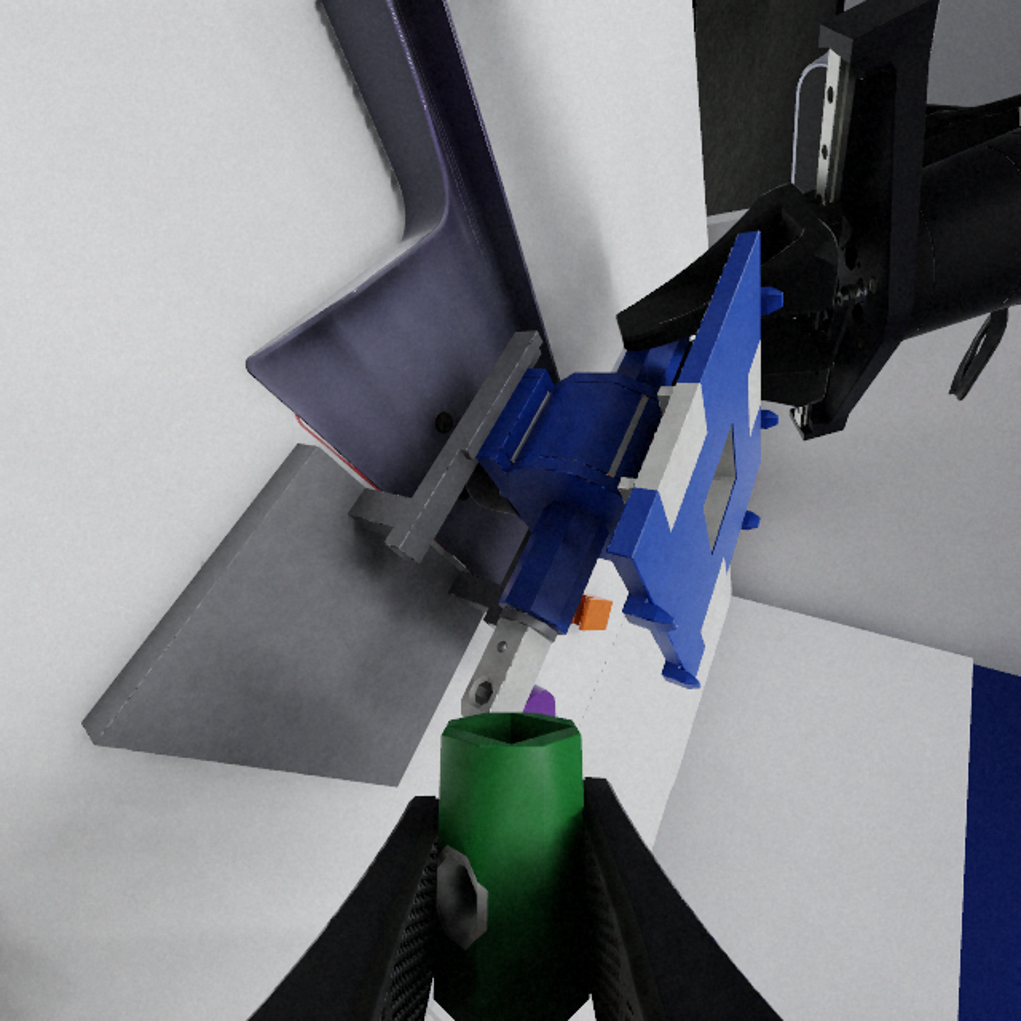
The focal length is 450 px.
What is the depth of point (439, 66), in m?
0.160
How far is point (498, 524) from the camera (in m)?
0.257
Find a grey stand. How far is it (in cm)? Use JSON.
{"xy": [340, 610], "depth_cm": 16.8}
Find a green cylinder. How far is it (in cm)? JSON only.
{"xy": [498, 924], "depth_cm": 7.1}
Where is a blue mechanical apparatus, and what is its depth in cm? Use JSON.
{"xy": [579, 471], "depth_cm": 14.3}
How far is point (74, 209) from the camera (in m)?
0.106
